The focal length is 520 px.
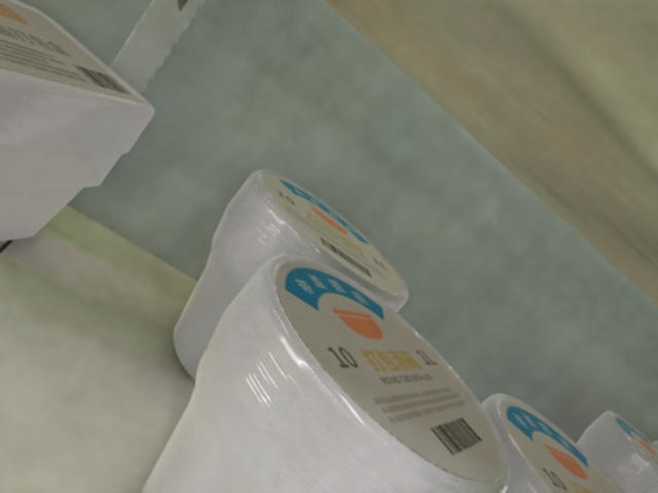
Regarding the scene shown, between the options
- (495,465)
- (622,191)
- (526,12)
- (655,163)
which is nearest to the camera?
(526,12)

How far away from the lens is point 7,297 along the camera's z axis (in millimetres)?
305

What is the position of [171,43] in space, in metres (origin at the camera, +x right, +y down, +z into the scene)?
(-0.123, -0.159, 0.406)

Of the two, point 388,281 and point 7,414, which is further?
point 388,281

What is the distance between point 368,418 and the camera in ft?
0.56

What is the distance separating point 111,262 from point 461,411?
29.5cm

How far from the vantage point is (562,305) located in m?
0.59

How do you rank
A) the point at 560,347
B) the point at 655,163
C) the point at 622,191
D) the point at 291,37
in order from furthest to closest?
the point at 560,347 → the point at 291,37 → the point at 622,191 → the point at 655,163

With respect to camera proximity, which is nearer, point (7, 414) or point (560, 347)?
point (7, 414)

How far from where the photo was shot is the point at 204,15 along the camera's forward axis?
40.9 cm

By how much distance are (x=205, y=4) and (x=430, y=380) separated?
33.2cm

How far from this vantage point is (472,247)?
53.8 centimetres

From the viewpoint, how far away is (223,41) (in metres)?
0.42

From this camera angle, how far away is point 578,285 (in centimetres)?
58.1

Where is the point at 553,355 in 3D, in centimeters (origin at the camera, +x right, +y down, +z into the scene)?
(26.8, 13.1, 61.9)

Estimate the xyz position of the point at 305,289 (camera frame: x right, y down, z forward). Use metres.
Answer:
(-0.010, 0.019, 0.234)

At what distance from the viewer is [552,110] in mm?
208

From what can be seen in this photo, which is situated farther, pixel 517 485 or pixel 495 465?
pixel 517 485

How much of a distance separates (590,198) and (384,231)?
226 millimetres

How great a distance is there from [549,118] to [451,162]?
0.28 m

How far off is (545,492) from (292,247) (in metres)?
0.18

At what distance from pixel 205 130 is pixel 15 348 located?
0.771 feet

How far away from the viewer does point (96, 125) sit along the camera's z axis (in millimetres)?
306
